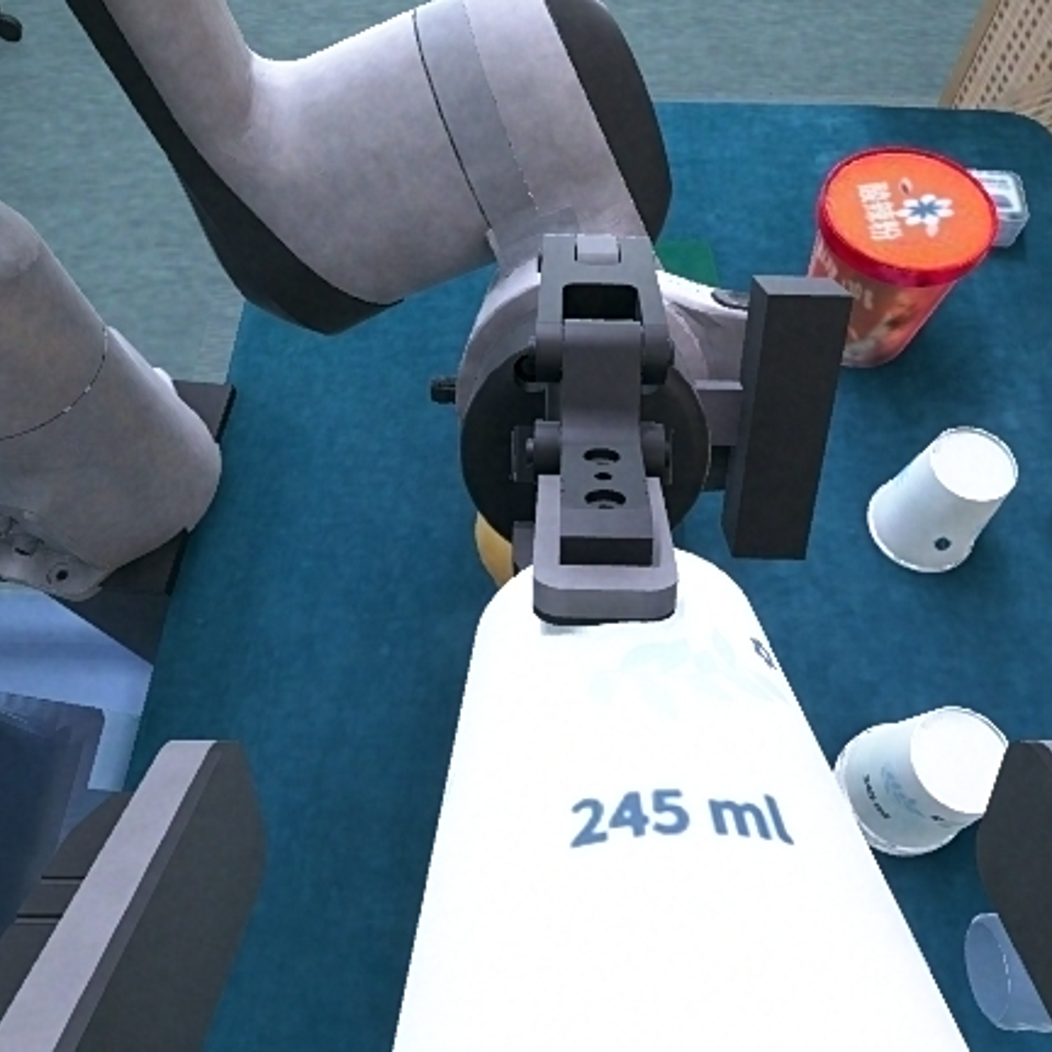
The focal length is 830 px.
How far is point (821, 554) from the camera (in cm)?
58.6
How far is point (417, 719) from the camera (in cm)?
53.3
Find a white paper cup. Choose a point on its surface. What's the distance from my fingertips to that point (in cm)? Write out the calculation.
Where the fingertips would meet: at (620, 759), depth ≈ 10.2 cm
White paper cup: at (972, 463), depth ≈ 52.3 cm
Forward = object depth − fingertip depth = 52.3 − 10.2 = 42.1 cm
Right of the fingertips ≈ 25.0 cm
Down from the fingertips ≈ -6.7 cm
Distance = √(forward² + right² + down²) = √(42.1² + 25.0² + (-6.7)²) = 49.4 cm
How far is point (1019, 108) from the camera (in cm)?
123.1
